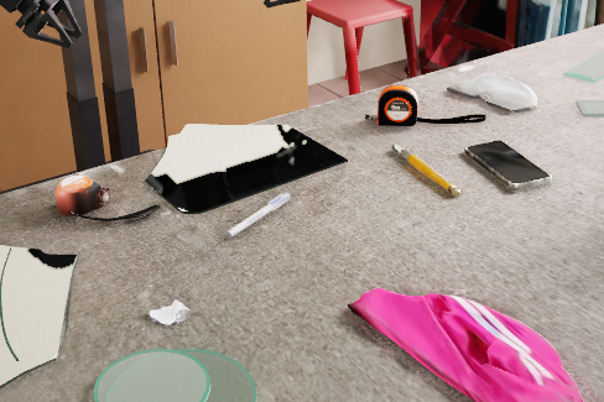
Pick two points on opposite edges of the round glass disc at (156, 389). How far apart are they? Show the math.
Physical size ≈ 13.0 cm
Edge pixels: (94, 389), (210, 389)
Apparent size = 210 - 94 = 116 px
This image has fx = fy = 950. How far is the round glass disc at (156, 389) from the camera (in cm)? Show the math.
Distance = focal length × physical size / apparent size = 950 × 13.0 / 116 = 106.5 cm
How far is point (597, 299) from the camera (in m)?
1.173
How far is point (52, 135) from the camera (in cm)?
283.2
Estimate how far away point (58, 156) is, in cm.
286.7
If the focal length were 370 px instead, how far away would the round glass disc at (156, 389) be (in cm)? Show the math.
Distance = focal length × physical size / apparent size = 370 × 13.0 / 116 = 41.5 cm
